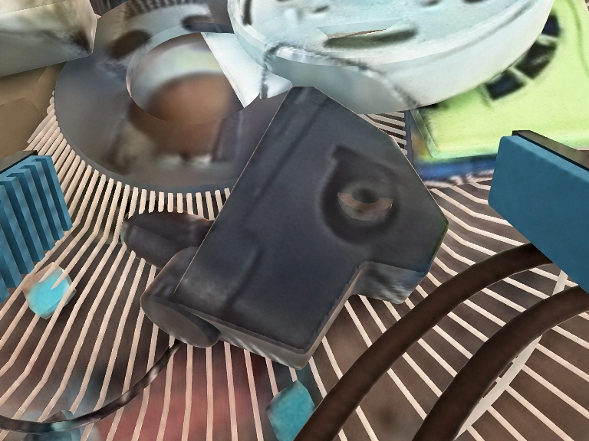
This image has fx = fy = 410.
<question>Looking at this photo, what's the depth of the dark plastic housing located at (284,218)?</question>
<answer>Roughly 10.4 centimeters</answer>
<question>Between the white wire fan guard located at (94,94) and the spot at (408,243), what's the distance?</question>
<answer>Roughly 10.5 centimeters</answer>
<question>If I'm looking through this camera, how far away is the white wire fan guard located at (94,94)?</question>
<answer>Roughly 13.0 centimeters</answer>
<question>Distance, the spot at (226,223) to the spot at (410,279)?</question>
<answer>Roughly 4.8 centimeters</answer>
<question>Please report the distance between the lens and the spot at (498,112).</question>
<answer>Roughly 13.0 centimeters</answer>
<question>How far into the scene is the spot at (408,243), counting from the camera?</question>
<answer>Roughly 10.1 centimeters</answer>
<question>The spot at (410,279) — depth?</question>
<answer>Roughly 10.1 centimeters</answer>
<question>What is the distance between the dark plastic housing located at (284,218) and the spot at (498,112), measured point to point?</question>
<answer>Roughly 7.9 centimeters</answer>
